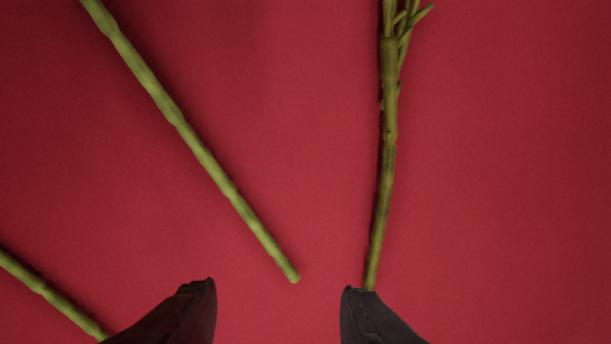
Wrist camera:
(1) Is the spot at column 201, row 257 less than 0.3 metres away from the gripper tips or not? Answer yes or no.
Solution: yes
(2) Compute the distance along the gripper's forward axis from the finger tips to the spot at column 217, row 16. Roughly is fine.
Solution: 0.12 metres
